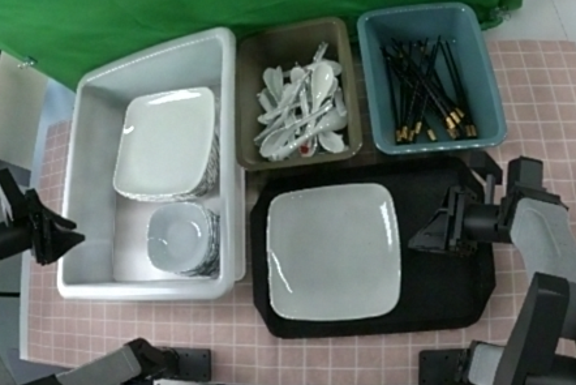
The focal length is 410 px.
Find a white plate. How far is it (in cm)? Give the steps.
Location: (314, 231)
Endpoints: (334, 185), (334, 319)
Size in pixels = 319 - 185 = 134 px
Physical size ~ 24.0 cm
Distance = focal length * physical size / size in pixels = 410 * 24.0 / 134 = 73.4 cm
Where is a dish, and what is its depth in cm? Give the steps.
Location: (181, 229)
Endpoints: (177, 202), (177, 272)
Size in pixels = 272 - 202 = 70 px
Physical size ~ 12.7 cm
Distance = focal length * physical size / size in pixels = 410 * 12.7 / 70 = 74.4 cm
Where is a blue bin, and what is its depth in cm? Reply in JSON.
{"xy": [480, 97], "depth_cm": 62.8}
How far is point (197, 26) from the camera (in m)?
0.73
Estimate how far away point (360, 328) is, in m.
0.70
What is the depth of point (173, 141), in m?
0.83
